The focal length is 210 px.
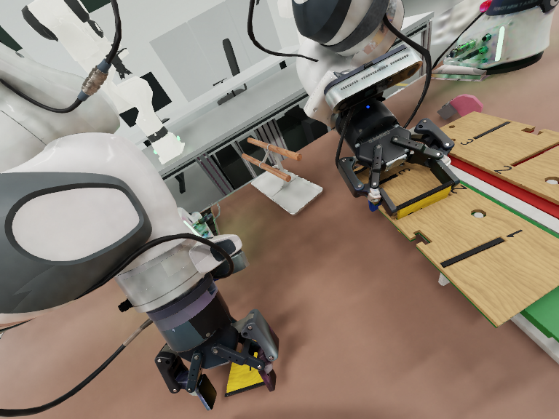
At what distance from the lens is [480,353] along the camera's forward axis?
0.238m

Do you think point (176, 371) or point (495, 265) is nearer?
point (495, 265)

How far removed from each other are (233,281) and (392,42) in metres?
0.510

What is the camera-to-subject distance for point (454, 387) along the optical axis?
229mm

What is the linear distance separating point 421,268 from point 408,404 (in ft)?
0.567

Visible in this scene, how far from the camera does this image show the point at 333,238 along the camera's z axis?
1.377 ft

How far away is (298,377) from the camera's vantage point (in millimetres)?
288

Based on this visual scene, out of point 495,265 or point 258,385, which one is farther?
point 258,385

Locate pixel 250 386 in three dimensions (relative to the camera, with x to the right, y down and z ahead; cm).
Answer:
(-4.1, 25.2, 29.7)

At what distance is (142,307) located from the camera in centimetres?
20.7

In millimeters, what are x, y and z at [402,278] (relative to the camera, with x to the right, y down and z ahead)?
(191, 106, 323)

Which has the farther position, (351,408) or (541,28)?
(541,28)

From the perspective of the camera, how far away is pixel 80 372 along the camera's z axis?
433 mm

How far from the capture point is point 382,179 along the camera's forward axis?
0.342 m

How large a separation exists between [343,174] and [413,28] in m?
1.576

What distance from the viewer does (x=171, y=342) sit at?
0.225 m

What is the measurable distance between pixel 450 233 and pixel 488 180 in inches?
4.34
